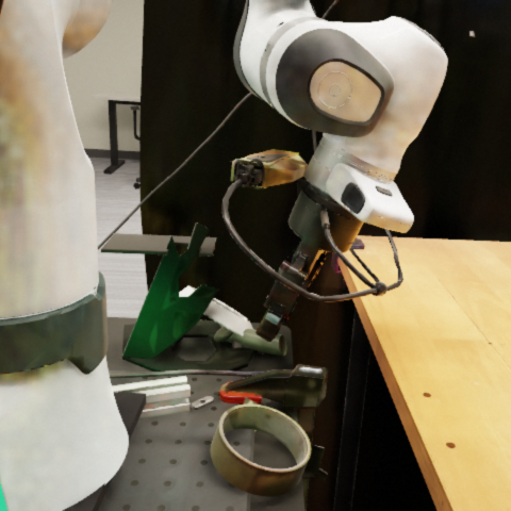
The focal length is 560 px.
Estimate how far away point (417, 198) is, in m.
1.145
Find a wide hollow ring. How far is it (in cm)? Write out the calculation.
Location: (242, 475)
Opposite edges: (215, 432), (304, 468)
Span in the image = √((304 - 215)² + (468 - 432)²) = 96 px
Actual span ≈ 7.9 cm
Distance = focal length · actual span / span in the image = 560 · 7.9 / 96 = 46.1 cm
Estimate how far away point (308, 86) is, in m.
0.473
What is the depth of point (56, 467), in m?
0.368
